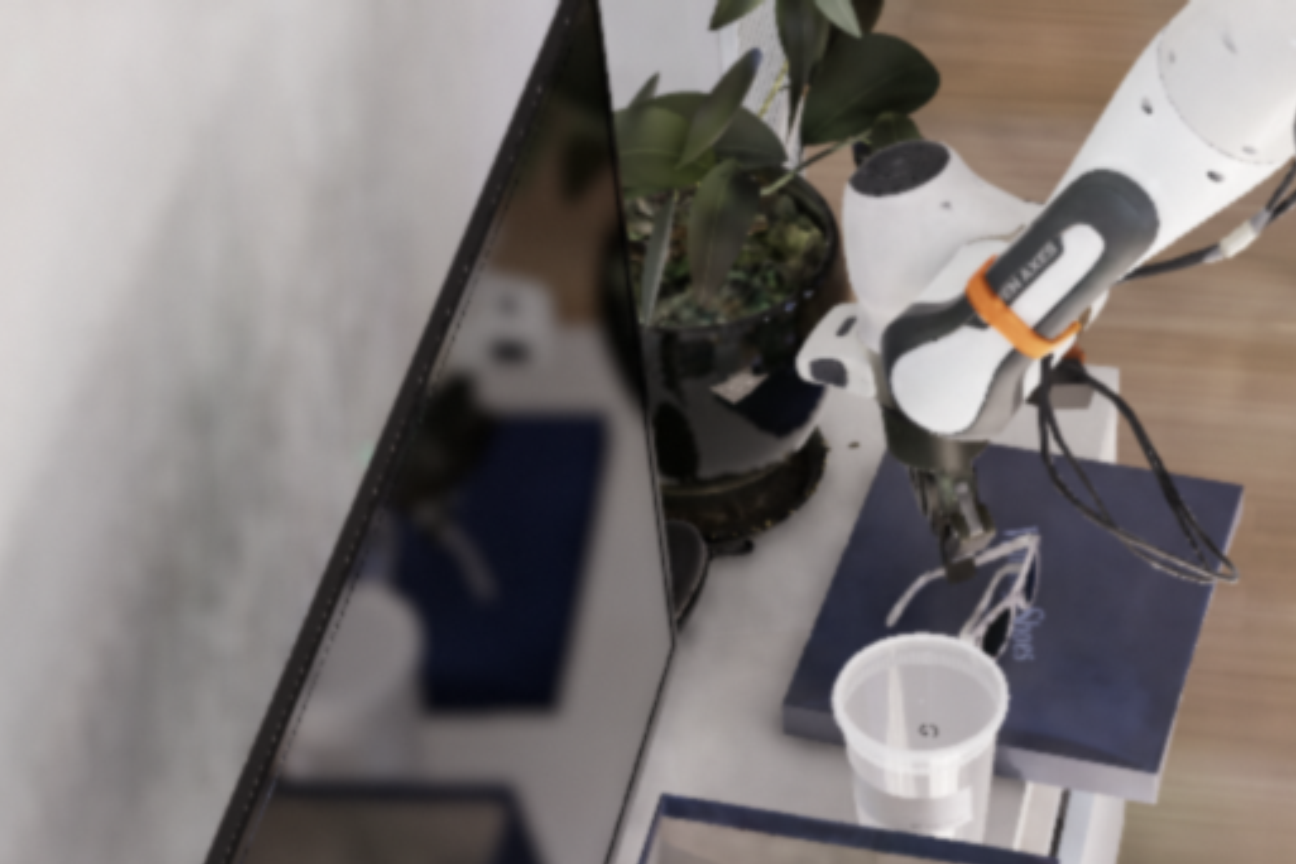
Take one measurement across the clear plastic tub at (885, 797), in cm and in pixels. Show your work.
True size ≈ 9.6 cm
Edge pixels: (849, 764), (989, 781)
Size in the image = √((989 − 849)² + (781 − 764)²) = 141 px
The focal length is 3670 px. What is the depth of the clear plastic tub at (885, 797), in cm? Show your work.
Depth = focal length × true size / size in the image = 3670 × 9.6 / 141 = 249.9 cm
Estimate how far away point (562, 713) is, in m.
2.33
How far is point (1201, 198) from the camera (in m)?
2.21
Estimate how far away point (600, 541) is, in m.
2.38
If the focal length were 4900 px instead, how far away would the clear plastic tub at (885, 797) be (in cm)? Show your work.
Depth = focal length × true size / size in the image = 4900 × 9.6 / 141 = 333.6 cm
